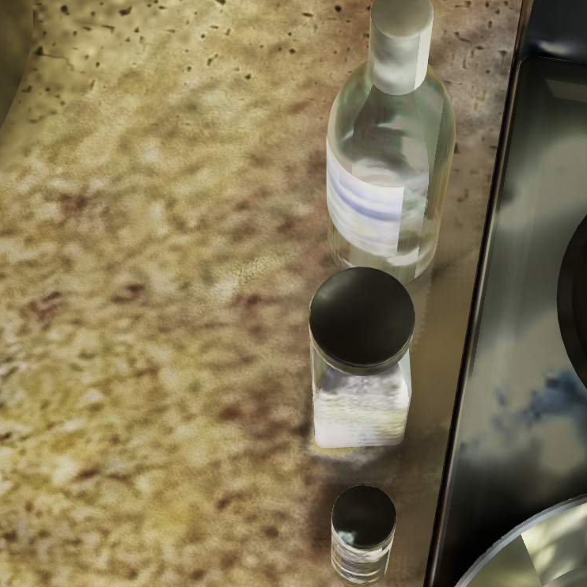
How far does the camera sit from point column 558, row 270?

96.8 centimeters.

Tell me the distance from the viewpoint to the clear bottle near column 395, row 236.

93.2 centimeters.

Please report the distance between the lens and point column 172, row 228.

103.8 centimeters.

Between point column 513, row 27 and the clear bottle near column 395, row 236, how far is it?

22.1 centimeters.

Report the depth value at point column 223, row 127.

105.9 centimeters.

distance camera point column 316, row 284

102.4 centimeters.

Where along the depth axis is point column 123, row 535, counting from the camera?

97.5 centimeters.

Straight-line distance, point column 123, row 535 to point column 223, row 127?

27.0 centimeters.

